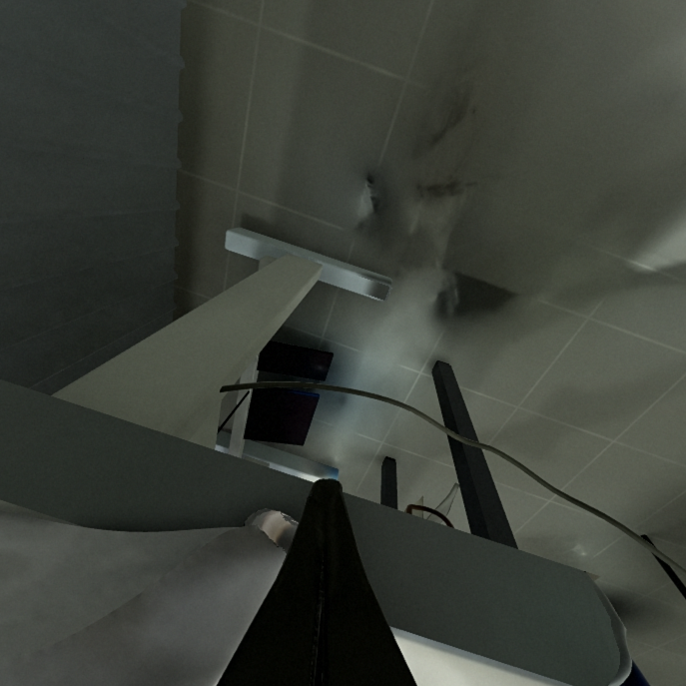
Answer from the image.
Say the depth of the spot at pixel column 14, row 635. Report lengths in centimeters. Somewhere near 7.2 cm.
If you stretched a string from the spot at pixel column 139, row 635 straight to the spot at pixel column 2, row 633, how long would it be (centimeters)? Around 2.9 cm.
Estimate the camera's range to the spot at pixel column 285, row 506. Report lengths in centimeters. Close to 12.0 cm.
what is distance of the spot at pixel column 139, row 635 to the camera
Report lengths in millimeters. 79 mm from the camera.
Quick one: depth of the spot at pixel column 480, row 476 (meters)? 0.550 m.
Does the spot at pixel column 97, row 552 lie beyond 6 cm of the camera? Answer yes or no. yes
